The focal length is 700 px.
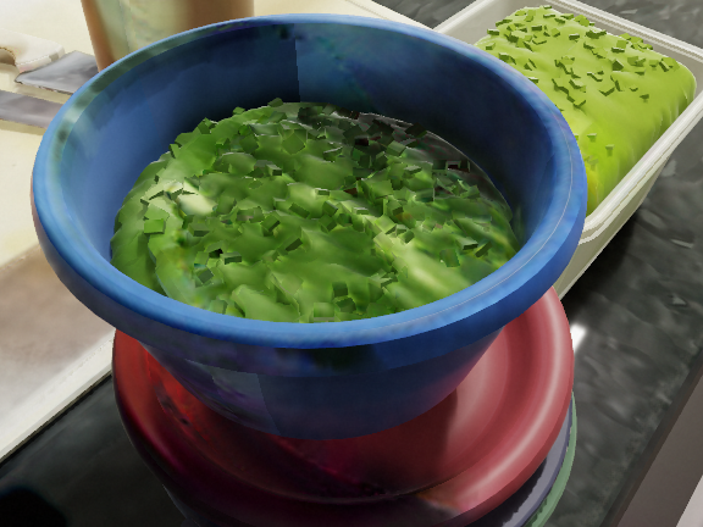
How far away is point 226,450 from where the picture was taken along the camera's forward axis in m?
0.256

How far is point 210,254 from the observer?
223 mm

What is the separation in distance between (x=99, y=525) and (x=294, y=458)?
0.128m

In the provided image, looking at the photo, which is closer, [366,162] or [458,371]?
[458,371]

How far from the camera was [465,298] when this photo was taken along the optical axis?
0.177 metres

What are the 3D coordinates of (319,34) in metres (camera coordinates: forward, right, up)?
(0.280, -0.013, 0.091)

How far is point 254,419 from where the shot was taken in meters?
0.222

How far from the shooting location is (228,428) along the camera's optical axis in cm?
26.2

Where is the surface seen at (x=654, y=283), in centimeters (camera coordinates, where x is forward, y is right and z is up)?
(43.4, 18.7, -1.2)

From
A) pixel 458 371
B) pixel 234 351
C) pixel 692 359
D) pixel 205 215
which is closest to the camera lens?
pixel 234 351

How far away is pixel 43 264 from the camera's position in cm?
42.0

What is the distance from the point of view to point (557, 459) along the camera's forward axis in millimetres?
261

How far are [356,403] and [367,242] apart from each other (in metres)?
0.055

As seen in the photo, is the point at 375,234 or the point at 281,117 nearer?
the point at 375,234

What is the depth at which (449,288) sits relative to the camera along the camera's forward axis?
221mm

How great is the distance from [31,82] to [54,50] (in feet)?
0.113

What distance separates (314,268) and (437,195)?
5.7 centimetres
